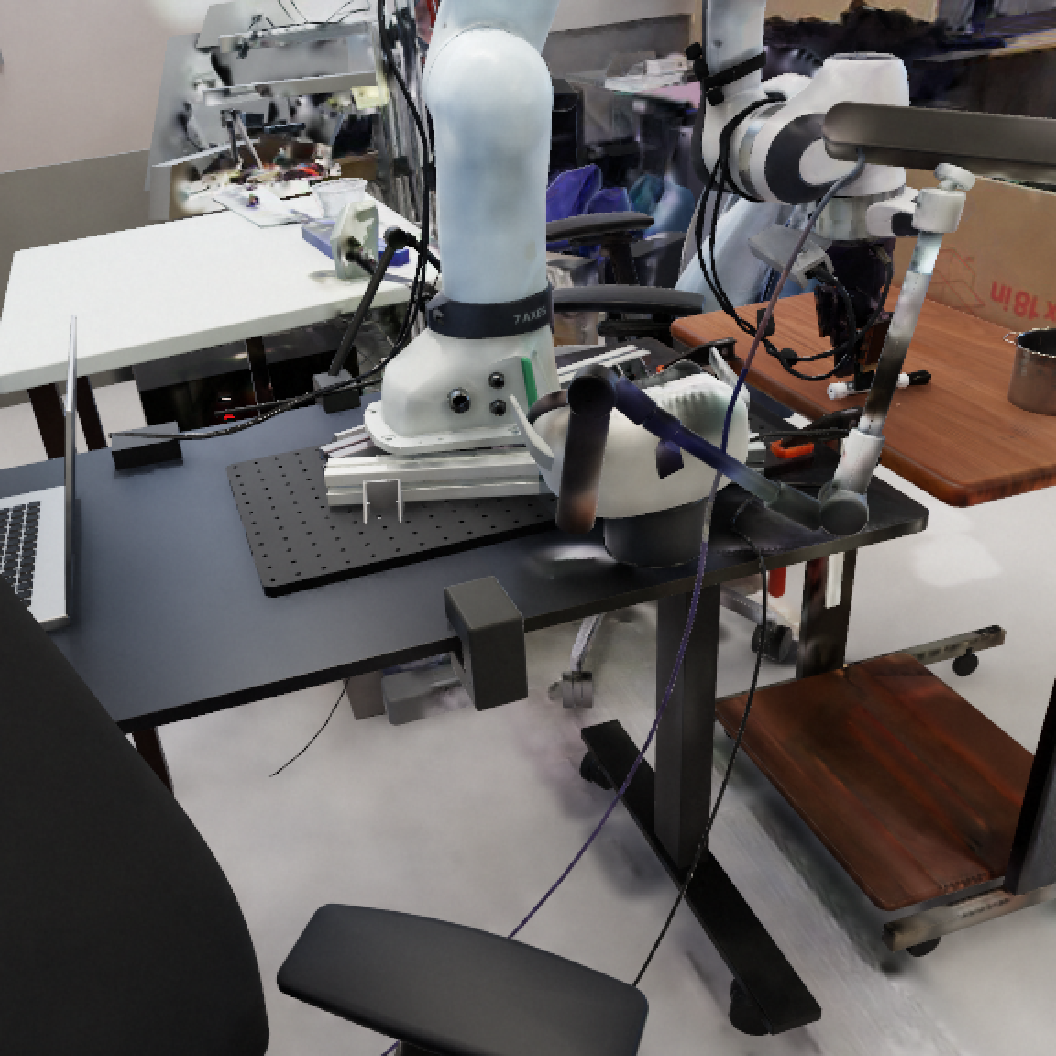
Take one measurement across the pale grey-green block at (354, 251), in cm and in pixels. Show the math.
Real size ≈ 11.7 cm
Edges: (354, 201), (354, 278)
Size in the image = 278 - 201 = 77 px
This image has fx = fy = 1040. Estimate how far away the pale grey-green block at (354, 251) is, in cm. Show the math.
Distance from the camera = focal length · real size / size in the image = 1040 · 11.7 / 77 = 158.0 cm
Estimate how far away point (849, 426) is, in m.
1.123
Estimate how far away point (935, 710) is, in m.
1.741
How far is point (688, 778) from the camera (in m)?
1.457
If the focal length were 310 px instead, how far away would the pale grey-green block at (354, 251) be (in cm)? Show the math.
Distance from the camera = focal length · real size / size in the image = 310 · 11.7 / 77 = 47.1 cm
